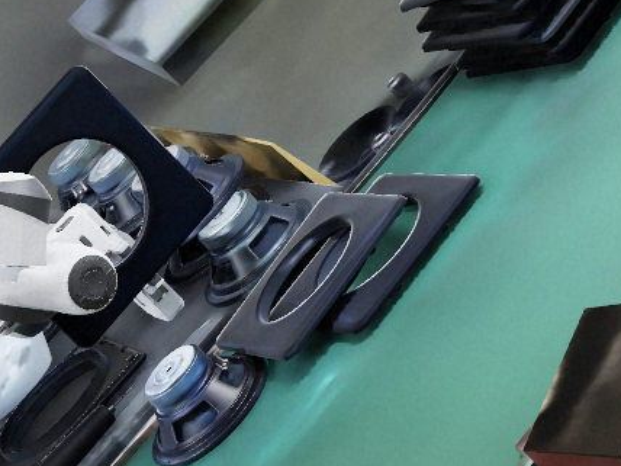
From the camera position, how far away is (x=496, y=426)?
3.528m

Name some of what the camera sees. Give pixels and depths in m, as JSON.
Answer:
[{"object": "black speaker", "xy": [227, 392], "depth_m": 4.064}, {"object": "black electric screwdriver", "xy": [64, 453], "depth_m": 4.263}]

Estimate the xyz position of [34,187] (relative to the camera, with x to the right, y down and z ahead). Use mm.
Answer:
(-342, -56, 3723)

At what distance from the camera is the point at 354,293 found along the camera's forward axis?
13.189ft

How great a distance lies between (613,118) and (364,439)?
0.541 m

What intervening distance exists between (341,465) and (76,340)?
18.44 inches

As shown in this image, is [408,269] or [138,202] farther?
[138,202]

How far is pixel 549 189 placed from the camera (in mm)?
3885

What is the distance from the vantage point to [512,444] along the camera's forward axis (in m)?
3.468

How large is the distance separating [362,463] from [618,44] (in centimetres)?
73.0

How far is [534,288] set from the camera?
371.3 cm

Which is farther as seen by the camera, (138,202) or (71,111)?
(138,202)

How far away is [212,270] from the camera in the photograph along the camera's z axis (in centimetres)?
441.3

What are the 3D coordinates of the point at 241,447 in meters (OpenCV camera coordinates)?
(-0.091, 0.284, 3.986)

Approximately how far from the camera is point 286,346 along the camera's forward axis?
400.4 centimetres

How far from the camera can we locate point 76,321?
13.163 feet

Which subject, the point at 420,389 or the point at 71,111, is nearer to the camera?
the point at 420,389

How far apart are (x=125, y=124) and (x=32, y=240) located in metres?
0.356
